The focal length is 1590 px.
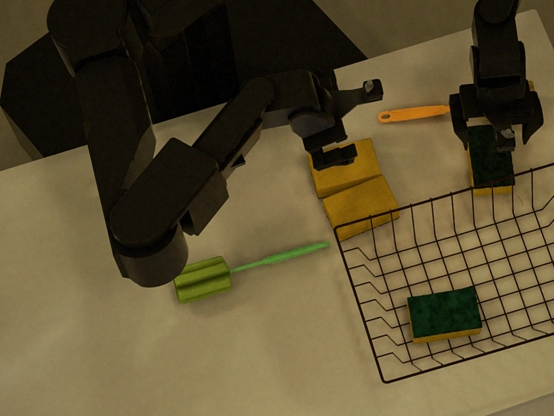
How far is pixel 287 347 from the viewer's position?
2.404m

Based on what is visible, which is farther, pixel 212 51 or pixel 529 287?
pixel 212 51

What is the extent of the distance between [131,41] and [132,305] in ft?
1.330

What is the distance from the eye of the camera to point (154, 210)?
6.959ft

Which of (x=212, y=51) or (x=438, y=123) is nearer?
(x=438, y=123)

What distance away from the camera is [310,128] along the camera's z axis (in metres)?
2.295

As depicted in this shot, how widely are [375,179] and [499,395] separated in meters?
0.378

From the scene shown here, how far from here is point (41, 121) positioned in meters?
3.080

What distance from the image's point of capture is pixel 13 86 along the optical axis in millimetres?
3108

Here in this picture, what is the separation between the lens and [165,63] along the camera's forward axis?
277.2 centimetres

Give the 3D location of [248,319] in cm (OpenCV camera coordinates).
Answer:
(-4.3, 16.9, 242.2)

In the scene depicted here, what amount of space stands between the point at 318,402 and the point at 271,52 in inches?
37.27

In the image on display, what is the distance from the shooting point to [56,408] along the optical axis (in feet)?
7.833

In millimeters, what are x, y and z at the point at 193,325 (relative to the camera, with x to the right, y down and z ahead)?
(-127, 179, 2422)

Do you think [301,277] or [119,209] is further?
[301,277]

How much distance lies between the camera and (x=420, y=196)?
8.129ft

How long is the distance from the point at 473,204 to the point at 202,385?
19.34 inches
